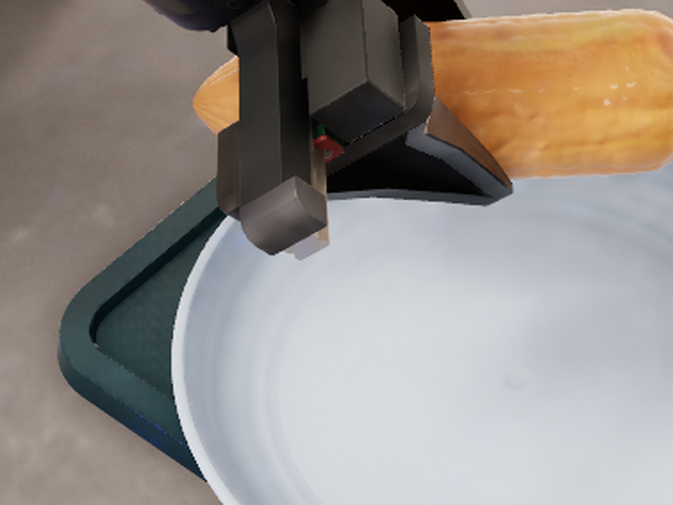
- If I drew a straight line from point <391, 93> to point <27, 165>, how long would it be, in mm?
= 251
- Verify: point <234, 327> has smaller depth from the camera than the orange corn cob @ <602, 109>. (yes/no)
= No
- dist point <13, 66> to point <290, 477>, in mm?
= 230
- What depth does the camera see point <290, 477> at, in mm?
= 426
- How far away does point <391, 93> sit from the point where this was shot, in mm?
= 320
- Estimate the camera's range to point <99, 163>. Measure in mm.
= 538
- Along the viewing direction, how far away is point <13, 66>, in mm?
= 577
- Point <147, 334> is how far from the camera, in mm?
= 476
